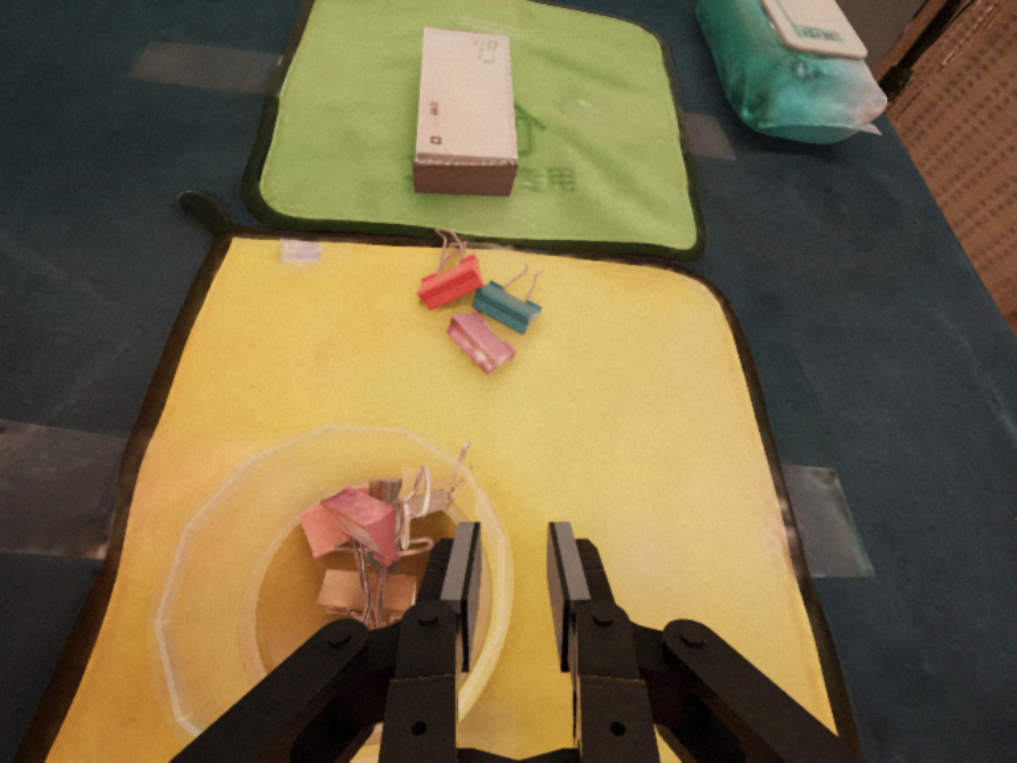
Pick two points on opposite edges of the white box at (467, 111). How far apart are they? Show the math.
Real size ≈ 5.8 cm
Edge pixels: (418, 109), (514, 114)
Size in pixels = √((514 - 418)² + (114 - 109)²) = 96 px
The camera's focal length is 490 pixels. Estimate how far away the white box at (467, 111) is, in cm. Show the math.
Depth = focal length · real size / size in pixels = 490 · 5.8 / 96 = 29.6 cm
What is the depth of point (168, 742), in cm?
16.1
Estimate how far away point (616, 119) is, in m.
0.35
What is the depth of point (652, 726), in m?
0.08
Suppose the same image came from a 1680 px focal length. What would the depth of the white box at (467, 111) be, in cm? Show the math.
Depth = focal length · real size / size in pixels = 1680 · 5.8 / 96 = 101.5 cm
